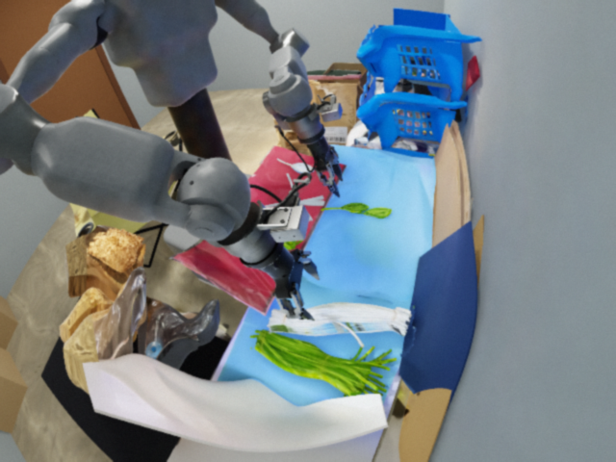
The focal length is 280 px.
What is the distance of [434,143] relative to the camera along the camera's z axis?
947 mm

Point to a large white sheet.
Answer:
(202, 420)

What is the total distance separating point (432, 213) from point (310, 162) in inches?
17.26

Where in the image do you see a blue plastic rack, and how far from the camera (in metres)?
(424, 101), 0.753 metres

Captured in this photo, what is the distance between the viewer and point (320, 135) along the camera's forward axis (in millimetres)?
614

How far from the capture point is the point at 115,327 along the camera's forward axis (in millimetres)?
405

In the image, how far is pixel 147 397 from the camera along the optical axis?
1.097ft

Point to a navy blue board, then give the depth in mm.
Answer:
(440, 362), 443 mm

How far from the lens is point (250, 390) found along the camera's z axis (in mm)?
504

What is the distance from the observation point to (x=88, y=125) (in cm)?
23.9

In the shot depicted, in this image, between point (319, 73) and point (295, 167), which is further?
point (319, 73)

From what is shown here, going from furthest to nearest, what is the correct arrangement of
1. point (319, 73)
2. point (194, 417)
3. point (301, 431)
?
point (319, 73)
point (301, 431)
point (194, 417)

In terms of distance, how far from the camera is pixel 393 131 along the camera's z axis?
3.067 feet

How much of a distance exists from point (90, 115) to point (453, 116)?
1697 millimetres

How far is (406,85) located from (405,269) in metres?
0.888

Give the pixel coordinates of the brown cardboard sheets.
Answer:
(448, 215)

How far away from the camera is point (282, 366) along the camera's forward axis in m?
0.521

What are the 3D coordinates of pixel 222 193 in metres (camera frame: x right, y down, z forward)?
(-0.093, -0.041, 0.293)

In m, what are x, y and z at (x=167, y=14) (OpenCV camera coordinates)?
(-0.319, -0.492, 0.440)

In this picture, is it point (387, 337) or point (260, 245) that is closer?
point (260, 245)

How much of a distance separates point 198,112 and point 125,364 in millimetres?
654
